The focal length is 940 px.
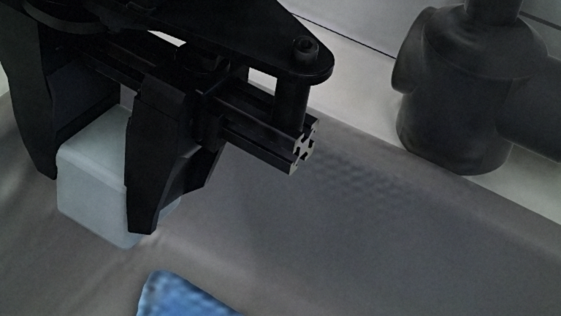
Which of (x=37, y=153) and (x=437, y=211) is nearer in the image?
(x=37, y=153)

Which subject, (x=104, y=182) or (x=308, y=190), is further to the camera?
(x=308, y=190)

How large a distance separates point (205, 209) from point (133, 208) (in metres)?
0.110

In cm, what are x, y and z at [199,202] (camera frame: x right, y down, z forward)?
(-2.9, 1.6, 33.8)

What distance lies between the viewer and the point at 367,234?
1.010ft

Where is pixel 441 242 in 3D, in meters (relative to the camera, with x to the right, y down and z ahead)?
(0.050, 0.026, 0.295)

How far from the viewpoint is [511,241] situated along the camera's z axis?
0.922 ft

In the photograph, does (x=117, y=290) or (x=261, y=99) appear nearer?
(x=261, y=99)

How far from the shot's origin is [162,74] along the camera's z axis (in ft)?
0.670

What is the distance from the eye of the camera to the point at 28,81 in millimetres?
226

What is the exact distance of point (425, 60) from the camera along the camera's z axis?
0.930ft

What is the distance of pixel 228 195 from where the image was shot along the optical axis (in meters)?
0.330

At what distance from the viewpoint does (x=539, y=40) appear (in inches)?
11.26

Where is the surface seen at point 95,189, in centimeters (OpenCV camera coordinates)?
(-4.6, 0.8, 23.5)

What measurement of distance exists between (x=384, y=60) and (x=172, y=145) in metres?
0.148

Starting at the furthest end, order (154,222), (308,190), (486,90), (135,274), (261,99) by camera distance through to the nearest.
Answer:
1. (135,274)
2. (308,190)
3. (486,90)
4. (154,222)
5. (261,99)

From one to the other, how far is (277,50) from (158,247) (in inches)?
6.63

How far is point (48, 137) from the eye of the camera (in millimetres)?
235

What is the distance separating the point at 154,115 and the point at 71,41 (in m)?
0.033

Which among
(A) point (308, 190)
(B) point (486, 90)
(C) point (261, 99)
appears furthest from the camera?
(A) point (308, 190)

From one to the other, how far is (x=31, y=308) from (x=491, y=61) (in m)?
0.172

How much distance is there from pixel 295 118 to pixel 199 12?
0.030 metres

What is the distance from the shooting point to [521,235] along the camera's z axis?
0.279m
